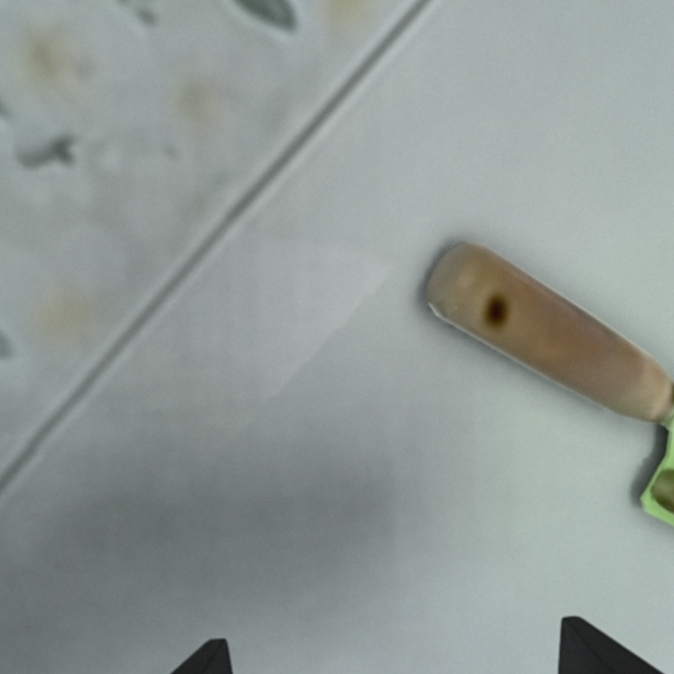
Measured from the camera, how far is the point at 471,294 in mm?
168

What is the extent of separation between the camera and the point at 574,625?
3.86 inches

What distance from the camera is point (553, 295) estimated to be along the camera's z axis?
0.18 metres

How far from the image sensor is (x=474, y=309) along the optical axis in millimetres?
170

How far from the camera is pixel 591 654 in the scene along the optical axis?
88 mm

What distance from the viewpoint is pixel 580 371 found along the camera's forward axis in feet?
0.59

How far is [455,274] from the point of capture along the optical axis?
171mm

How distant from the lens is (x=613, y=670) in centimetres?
8.1
